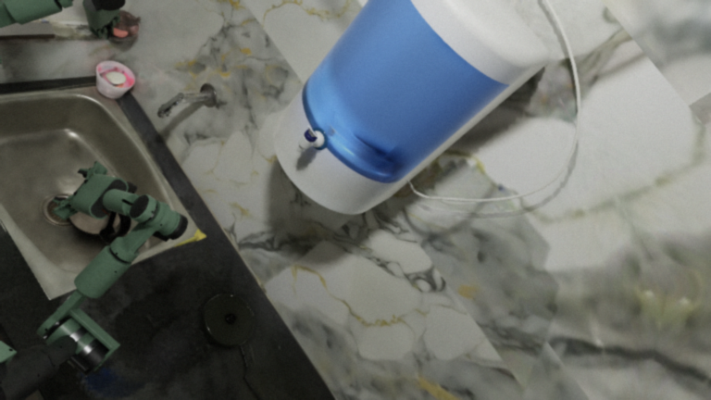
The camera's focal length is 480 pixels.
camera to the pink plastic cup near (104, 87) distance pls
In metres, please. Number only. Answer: 1.52
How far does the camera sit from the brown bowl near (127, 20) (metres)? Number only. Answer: 1.46
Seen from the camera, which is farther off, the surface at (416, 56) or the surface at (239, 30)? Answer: surface at (239, 30)
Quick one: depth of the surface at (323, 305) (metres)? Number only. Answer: 1.41
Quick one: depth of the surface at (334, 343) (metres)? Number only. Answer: 1.43
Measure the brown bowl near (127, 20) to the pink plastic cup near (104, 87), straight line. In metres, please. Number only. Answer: 0.22
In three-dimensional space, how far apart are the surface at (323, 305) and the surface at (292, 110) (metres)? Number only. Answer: 0.65
